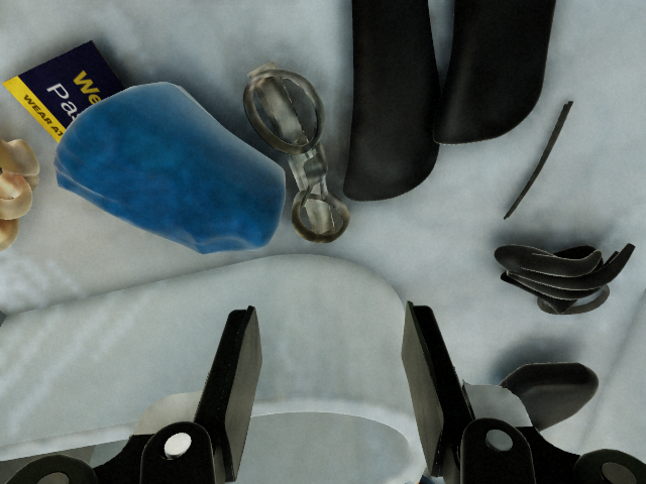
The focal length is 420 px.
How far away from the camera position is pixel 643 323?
23.1 centimetres

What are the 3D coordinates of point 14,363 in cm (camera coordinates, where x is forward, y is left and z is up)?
(18.3, 13.6, -5.4)

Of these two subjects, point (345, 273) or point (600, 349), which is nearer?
point (345, 273)

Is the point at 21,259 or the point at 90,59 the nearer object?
the point at 90,59

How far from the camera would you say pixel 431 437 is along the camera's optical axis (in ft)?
0.296

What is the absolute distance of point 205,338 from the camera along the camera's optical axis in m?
0.166

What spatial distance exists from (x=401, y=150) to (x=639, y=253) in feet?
0.465

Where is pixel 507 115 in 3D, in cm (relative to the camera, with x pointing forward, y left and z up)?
(14.3, -6.3, 4.3)

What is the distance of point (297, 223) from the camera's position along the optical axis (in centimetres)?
17.2

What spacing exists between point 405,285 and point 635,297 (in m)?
0.130

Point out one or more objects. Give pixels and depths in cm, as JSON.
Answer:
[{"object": "hair pin", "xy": [557, 125], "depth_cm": 15.2}, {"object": "translucent grey hair clip", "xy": [308, 170], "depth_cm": 15.1}, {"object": "black comb", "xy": [506, 65], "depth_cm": 13.1}]

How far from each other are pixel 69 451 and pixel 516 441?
748mm

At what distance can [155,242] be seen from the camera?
0.598 ft

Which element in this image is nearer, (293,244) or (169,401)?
(169,401)

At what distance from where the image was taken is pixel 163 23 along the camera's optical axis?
0.125 metres

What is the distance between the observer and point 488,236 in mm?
190

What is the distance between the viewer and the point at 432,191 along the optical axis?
0.172 metres

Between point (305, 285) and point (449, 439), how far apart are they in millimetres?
103
